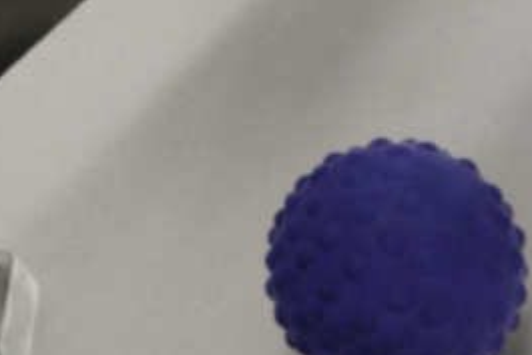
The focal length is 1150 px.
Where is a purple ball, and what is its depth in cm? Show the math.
Location: (412, 217)
Edges: (269, 270), (527, 270)
Apparent span = 527 − 269 = 258 px
Physical span ≈ 8.0 cm
Distance from the camera = focal length × physical span ÷ apparent span = 1150 × 8.0 ÷ 258 = 35.7 cm
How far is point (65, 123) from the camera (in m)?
0.566
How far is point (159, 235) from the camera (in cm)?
48.8
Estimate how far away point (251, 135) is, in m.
0.516
